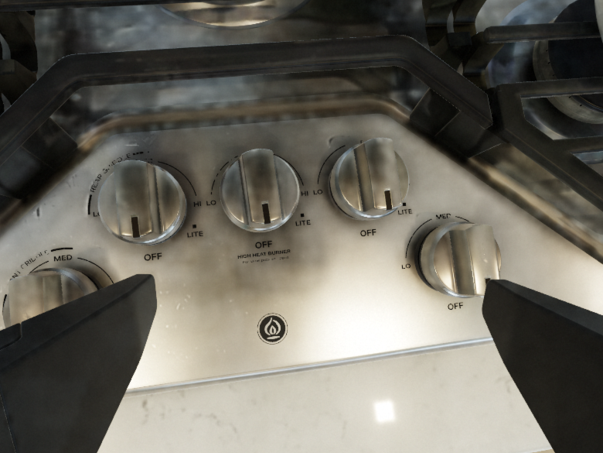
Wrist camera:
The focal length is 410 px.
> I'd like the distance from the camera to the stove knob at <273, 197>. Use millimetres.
About 202 millimetres
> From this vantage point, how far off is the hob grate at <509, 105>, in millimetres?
About 232 millimetres
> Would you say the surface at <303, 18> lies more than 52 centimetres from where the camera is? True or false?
False
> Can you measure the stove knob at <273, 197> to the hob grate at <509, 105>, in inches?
About 5.6 inches
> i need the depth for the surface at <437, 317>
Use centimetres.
About 24.9 centimetres
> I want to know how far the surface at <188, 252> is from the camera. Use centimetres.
About 23.4 centimetres
